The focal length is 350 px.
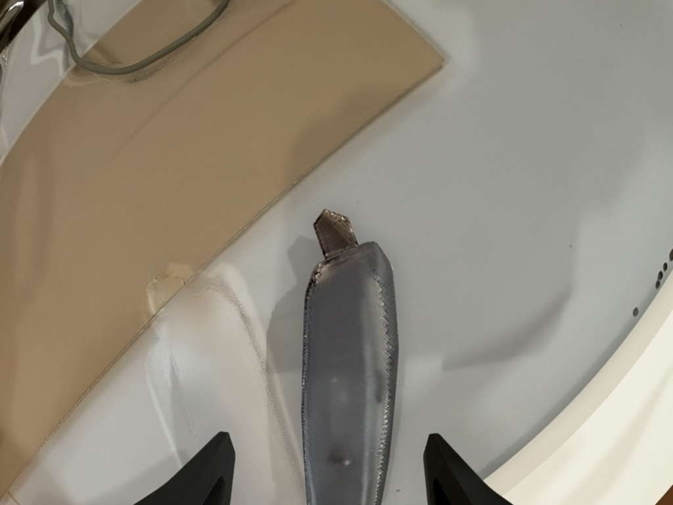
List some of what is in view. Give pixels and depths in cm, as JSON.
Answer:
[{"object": "thin wire", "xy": [197, 28], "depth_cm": 11.7}, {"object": "grey utility knife", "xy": [349, 377], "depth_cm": 11.3}]

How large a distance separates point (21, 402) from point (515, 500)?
10.25 inches

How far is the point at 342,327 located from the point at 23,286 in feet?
0.524

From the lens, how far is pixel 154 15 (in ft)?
0.396

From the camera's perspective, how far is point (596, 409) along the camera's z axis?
11.3 cm

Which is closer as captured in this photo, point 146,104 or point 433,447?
point 433,447

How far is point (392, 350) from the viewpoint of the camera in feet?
0.370

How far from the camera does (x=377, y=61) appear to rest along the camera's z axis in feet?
0.400

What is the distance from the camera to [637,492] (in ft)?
0.379

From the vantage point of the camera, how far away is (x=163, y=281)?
0.408 ft

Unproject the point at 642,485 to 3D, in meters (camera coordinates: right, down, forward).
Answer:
(0.181, 0.138, 0.115)

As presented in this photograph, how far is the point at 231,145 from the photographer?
4.84 inches

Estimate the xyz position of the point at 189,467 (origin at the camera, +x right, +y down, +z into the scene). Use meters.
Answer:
(-0.040, 0.058, 0.077)

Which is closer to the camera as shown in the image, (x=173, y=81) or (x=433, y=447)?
(x=433, y=447)

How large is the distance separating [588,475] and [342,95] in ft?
0.681

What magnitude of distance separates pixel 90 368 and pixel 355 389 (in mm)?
120

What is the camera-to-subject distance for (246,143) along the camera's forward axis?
123 mm
